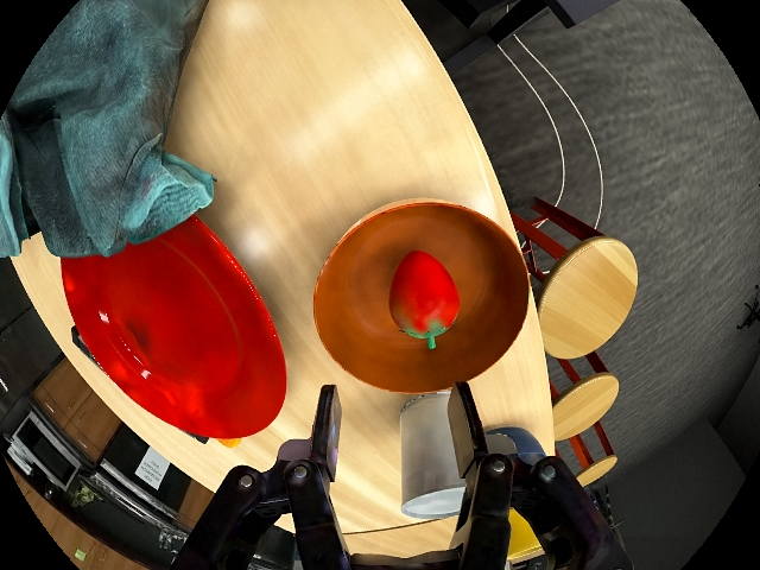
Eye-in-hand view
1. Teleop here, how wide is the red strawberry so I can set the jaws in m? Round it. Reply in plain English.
Side to side, the width of the red strawberry is about 0.04 m.
